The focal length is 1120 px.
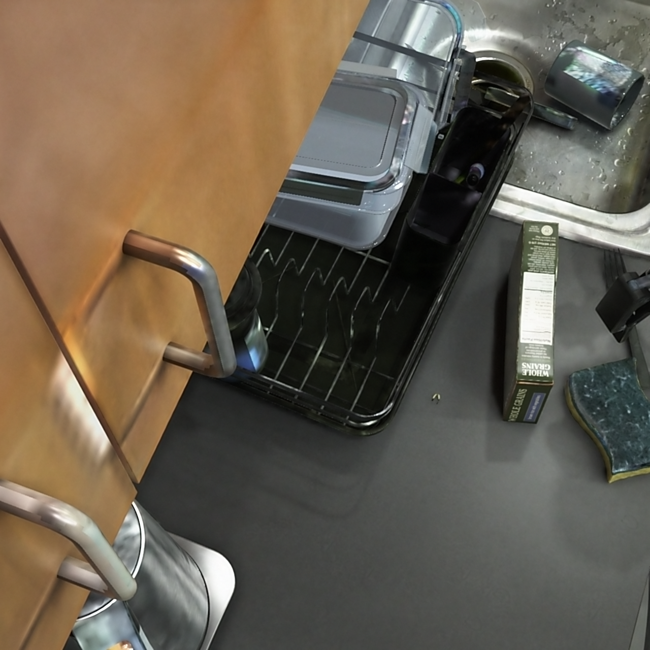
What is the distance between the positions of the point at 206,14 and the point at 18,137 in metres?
0.135

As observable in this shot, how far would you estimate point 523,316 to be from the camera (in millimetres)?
1035

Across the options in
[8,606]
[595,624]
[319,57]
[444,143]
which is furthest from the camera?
[444,143]

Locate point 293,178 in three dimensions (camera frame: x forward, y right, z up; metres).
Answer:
(1.022, -0.029, 0.134)

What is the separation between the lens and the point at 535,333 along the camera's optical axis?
102.7cm

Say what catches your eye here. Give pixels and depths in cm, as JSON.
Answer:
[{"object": "dish rack", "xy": [397, 384], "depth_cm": 97.7}, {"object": "shiny grey cup", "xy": [586, 91], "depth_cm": 135.3}]

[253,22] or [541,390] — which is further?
[541,390]

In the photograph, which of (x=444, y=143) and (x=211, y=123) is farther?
(x=444, y=143)

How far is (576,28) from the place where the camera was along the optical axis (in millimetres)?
1481

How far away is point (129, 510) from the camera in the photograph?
814mm

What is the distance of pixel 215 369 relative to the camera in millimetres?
504

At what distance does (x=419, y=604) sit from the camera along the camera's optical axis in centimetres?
101.1

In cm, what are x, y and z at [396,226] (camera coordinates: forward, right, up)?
(118.0, 7.5, 10.5)

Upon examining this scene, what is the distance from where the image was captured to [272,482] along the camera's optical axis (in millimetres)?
1069

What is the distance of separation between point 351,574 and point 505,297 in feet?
1.087

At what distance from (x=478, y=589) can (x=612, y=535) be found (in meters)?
0.137

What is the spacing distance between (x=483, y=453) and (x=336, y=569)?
0.181m

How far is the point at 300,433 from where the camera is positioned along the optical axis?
1.092 m
